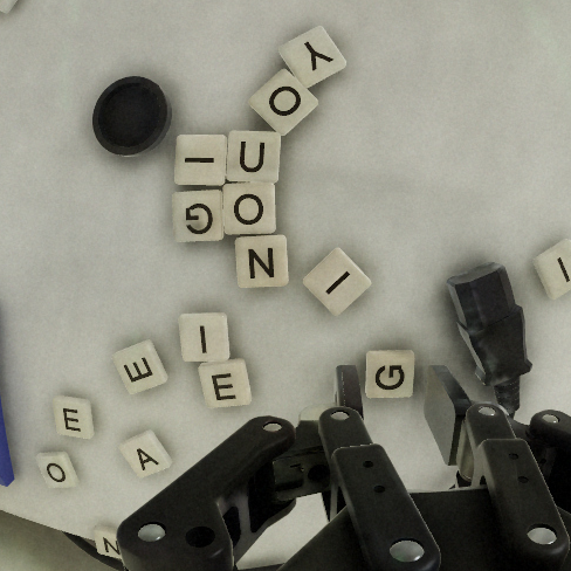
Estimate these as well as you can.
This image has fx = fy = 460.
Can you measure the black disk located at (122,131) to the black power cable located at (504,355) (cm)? 16.8 cm
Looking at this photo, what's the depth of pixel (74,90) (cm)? 16.5 cm
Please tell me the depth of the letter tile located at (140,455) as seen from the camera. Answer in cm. 18.7 cm
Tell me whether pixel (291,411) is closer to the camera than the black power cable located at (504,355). no
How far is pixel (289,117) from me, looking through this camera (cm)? 15.7 cm
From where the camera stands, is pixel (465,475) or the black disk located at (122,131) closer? pixel (465,475)
